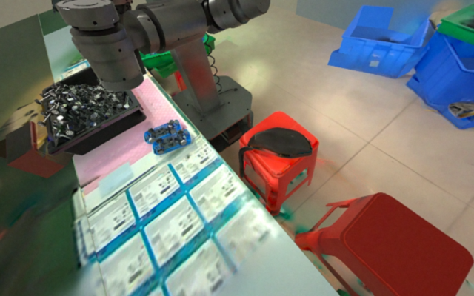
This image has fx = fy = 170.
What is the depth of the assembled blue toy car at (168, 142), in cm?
56.4
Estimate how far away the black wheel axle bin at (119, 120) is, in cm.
55.8
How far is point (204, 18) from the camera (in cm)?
33.2
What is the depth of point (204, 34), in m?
0.356
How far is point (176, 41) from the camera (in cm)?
30.8
